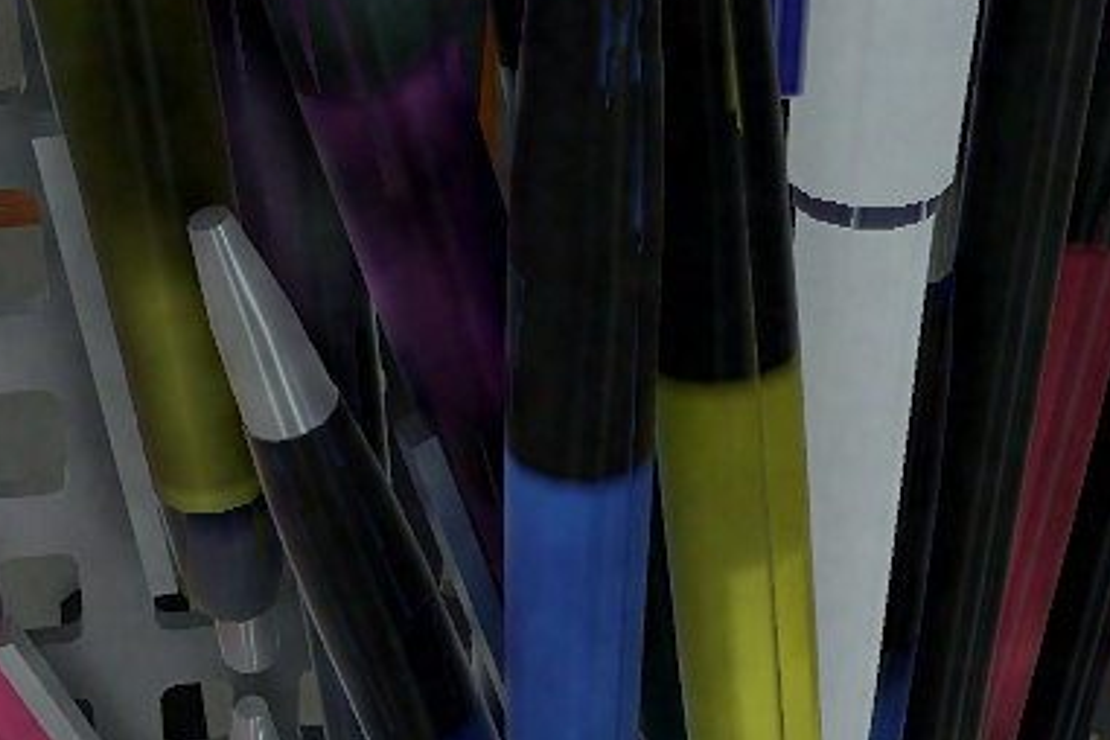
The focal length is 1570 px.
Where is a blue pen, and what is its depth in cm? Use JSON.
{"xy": [278, 362], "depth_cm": 11.1}
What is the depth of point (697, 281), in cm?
10.7
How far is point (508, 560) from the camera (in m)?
0.120
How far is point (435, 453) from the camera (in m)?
0.119
